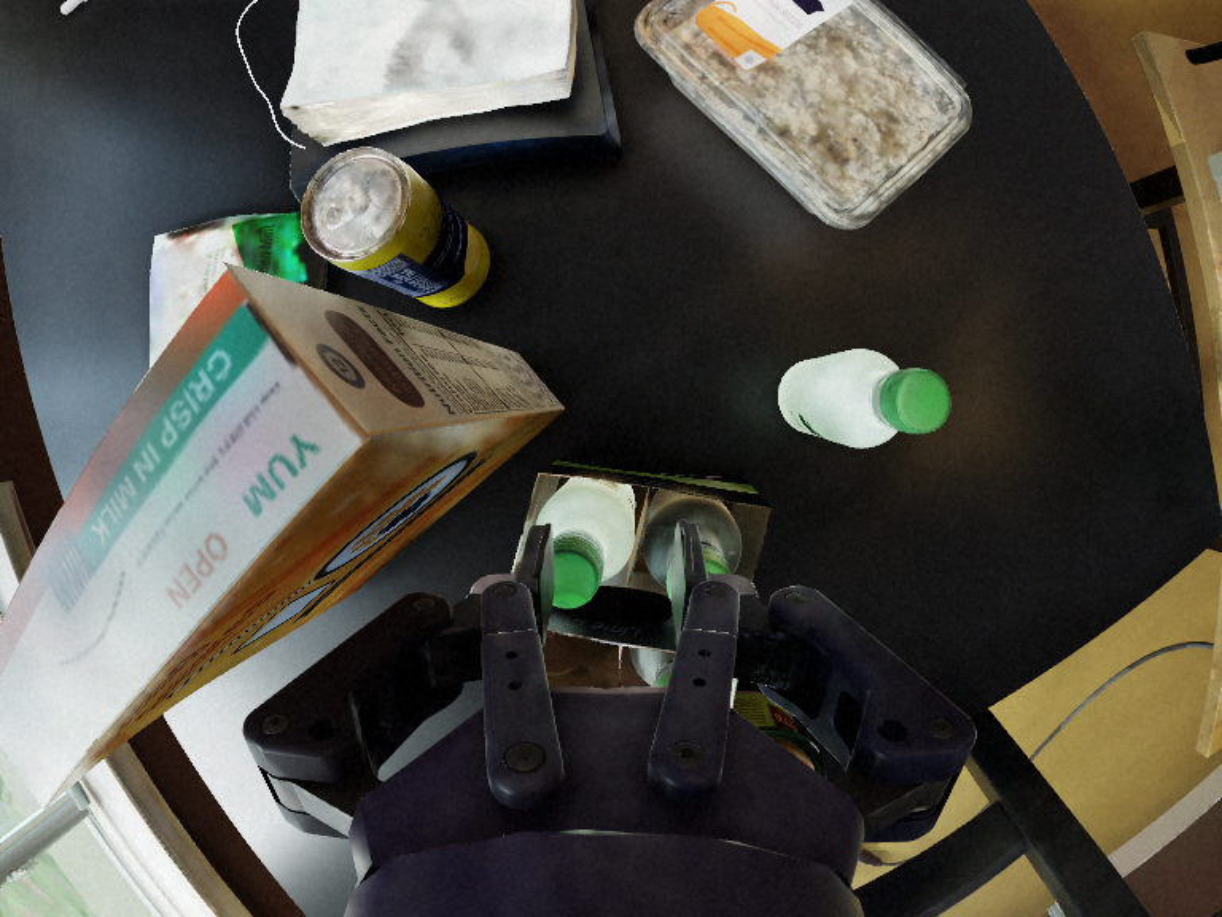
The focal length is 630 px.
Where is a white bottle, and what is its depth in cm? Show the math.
Location: (831, 397)
Edges: (839, 353), (839, 442)
Apparent span = 442 - 353 = 89 px
Physical span ≈ 4.3 cm
Distance = focal length · physical span / apparent span = 630 · 4.3 / 89 = 30.4 cm
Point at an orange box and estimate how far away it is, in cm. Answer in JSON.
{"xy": [393, 409], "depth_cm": 12.4}
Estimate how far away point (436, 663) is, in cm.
13.7
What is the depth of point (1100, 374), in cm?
36.9
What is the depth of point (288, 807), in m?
0.10
